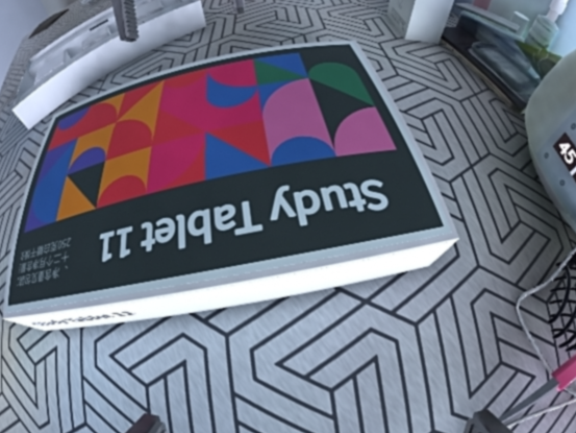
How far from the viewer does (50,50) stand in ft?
0.99

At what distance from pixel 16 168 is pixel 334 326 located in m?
0.35

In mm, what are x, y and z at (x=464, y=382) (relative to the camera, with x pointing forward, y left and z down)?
(123, -95, 88)

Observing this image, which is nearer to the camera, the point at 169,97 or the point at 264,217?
the point at 264,217

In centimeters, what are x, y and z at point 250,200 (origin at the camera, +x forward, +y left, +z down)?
(13.5, 1.7, -0.7)

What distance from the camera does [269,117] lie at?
160 millimetres

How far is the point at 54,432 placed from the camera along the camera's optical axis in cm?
11.5

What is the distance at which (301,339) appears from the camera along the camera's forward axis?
14.3 cm

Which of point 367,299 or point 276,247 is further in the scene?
point 367,299

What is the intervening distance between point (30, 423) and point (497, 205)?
0.37 meters

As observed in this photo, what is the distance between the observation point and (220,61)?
0.19 m

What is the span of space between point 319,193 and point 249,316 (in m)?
0.07

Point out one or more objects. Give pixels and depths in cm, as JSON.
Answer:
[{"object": "colourful box", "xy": [286, 141], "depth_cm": 15.1}, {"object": "black flat slab", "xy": [464, 40], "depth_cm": 26.7}, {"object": "small spray bottle", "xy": [540, 31], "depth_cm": 20.8}]

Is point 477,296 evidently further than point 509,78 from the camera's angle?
No

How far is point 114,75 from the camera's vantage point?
10.92 inches

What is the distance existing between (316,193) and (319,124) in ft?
0.15

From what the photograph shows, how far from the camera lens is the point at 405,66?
0.813 feet

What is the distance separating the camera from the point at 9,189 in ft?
0.71
